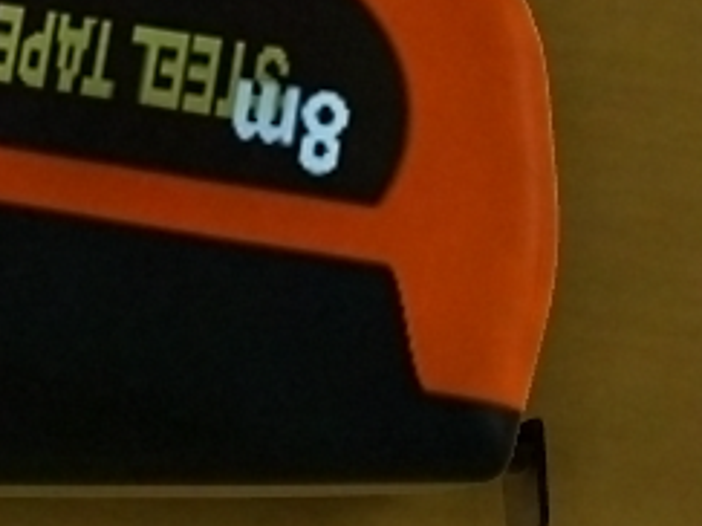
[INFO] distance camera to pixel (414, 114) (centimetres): 15.8
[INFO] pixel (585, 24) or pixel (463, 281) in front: pixel (463, 281)
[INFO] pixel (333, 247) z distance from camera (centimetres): 15.5
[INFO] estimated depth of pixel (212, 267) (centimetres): 15.3
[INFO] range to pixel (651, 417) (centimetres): 20.1
